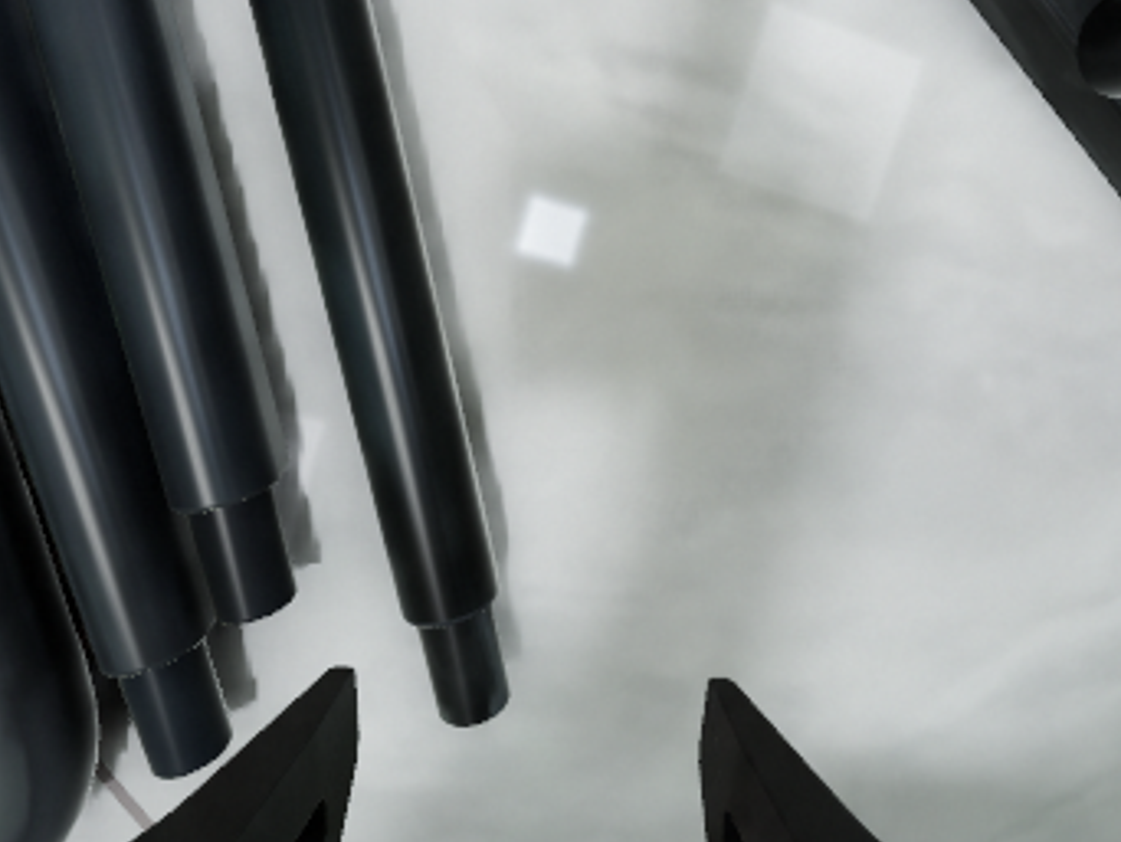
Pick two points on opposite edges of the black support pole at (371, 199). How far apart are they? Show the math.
True size ~ 2.8 cm
Edges: (301, 217), (412, 189)
Apparent size = sqrt((412 - 301)**2 + (217 - 189)**2) = 114 px
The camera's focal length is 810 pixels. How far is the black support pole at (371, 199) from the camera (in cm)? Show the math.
Distance from the camera = focal length * true size / apparent size = 810 * 2.8 / 114 = 19.9 cm
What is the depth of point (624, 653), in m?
0.259
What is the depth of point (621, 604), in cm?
25.6
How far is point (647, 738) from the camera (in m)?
0.265
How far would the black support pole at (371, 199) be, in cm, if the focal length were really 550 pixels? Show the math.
Distance from the camera = focal length * true size / apparent size = 550 * 2.8 / 114 = 13.5 cm
